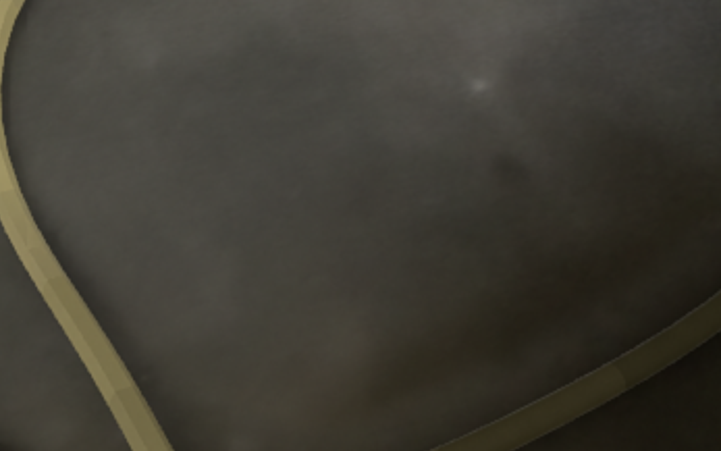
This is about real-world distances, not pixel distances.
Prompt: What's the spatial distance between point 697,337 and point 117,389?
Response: 18.5 centimeters

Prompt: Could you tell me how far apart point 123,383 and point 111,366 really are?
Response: 0.9 centimeters

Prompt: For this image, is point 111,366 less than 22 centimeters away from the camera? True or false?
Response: false

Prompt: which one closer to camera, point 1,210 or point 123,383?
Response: point 123,383

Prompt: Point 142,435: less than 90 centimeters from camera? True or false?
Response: true

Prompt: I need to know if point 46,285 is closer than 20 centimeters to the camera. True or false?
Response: false

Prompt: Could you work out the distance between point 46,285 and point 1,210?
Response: 5.5 centimeters

